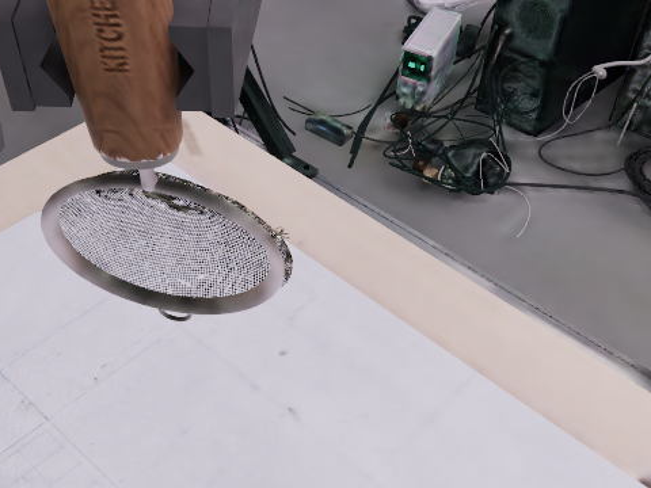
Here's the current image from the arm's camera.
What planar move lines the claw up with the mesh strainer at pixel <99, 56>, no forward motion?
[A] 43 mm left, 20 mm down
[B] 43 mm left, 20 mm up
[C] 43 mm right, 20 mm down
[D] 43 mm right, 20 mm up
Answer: [A]
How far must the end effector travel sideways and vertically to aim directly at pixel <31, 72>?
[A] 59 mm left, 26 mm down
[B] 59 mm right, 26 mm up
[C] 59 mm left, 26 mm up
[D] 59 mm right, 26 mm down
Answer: [A]
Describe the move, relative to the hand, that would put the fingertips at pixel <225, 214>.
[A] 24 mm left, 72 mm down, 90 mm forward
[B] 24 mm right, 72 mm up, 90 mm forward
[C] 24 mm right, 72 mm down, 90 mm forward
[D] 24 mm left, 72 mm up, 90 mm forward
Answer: [A]
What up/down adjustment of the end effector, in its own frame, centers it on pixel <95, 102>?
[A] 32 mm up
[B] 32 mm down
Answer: [B]
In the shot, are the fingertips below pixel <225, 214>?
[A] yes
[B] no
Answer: [B]
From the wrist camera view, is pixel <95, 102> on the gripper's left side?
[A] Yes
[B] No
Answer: [A]
